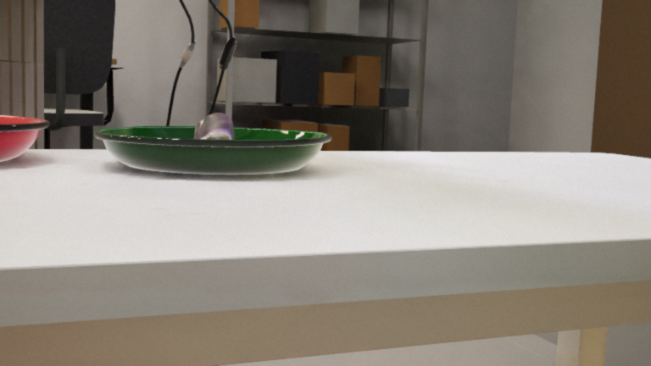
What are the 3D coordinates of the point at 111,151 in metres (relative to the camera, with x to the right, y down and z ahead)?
(-0.193, -0.029, 0.731)

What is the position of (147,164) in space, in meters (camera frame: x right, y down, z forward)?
(-0.154, -0.016, 0.705)

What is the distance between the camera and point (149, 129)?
2.792ft

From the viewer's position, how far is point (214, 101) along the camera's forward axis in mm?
1152

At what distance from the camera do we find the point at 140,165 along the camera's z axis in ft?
2.34

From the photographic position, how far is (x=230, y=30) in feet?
3.37

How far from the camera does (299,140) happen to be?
0.71 metres

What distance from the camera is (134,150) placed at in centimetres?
69.9

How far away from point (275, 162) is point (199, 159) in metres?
0.07

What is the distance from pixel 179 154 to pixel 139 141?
0.04 metres

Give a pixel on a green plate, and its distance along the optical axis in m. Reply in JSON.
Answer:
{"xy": [301, 144], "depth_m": 0.712}

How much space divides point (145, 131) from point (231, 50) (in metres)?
0.26

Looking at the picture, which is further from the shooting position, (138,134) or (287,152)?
(138,134)

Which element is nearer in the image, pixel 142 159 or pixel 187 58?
pixel 142 159

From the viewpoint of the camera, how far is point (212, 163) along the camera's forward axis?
0.69 m

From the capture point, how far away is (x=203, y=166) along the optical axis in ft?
2.27

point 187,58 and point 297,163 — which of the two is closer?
point 297,163

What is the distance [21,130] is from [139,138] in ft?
0.40
